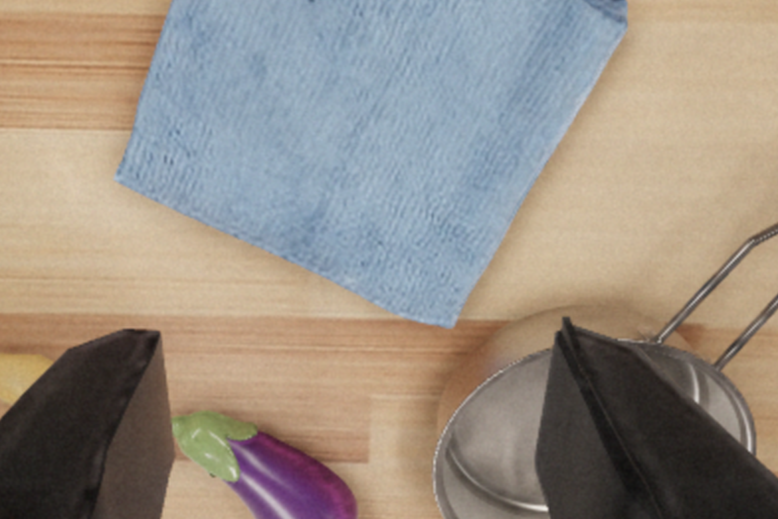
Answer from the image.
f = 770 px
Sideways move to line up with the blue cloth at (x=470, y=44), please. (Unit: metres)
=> From here, 0.030 metres right.
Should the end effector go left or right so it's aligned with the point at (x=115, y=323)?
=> I'd say left.
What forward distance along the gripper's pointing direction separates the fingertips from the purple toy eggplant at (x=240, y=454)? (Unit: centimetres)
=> 11.1 centimetres more.
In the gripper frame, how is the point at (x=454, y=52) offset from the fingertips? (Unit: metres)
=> The hand-frame displacement from the fingertips to the point at (x=454, y=52) is 0.027 metres right, 0.027 metres up and 0.111 metres forward.
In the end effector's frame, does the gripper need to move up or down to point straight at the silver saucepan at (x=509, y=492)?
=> Shift down.
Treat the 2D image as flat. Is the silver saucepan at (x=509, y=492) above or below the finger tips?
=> In the 2D image, the silver saucepan at (x=509, y=492) is below the finger tips.
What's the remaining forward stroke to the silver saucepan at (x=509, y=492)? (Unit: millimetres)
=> Looks like 122 millimetres.
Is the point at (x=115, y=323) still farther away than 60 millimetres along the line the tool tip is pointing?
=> yes
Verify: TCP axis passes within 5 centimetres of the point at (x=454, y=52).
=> yes
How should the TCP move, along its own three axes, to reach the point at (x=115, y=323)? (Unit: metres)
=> You'd move 0.075 metres left, 0.059 metres down and 0.121 metres forward.
